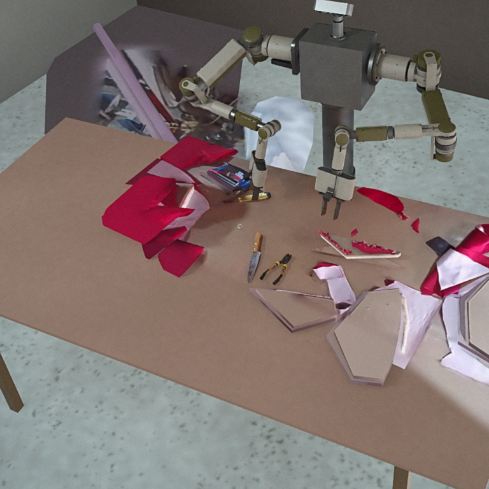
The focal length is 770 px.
In this image, is the beige polygonal cutout seen at (374, 318) narrower than 30 cm? Reply YES or NO.

YES

At what distance from the camera does the beige polygonal cutout seen at (374, 318) appear? Report lengths in cm. Round it.

Estimated at 272 cm.

